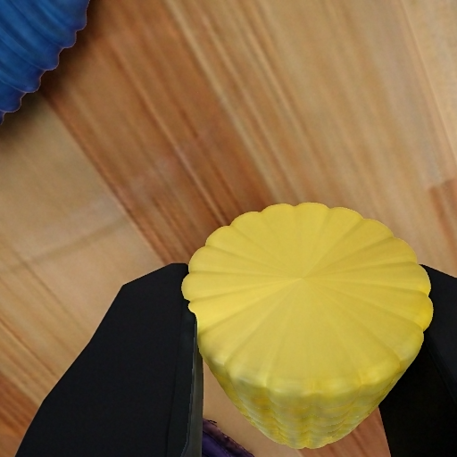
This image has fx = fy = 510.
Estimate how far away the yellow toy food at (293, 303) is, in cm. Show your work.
Physical size ≈ 3.2 cm
Edges: (212, 233), (392, 388)
Size in pixels = sqrt((392 - 212)^2 + (388 - 233)^2) = 238 px
Distance = focal length * physical size / size in pixels = 510 * 3.2 / 238 = 6.9 cm
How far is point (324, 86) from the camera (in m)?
0.10
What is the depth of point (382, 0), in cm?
8.9
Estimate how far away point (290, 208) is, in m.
0.08
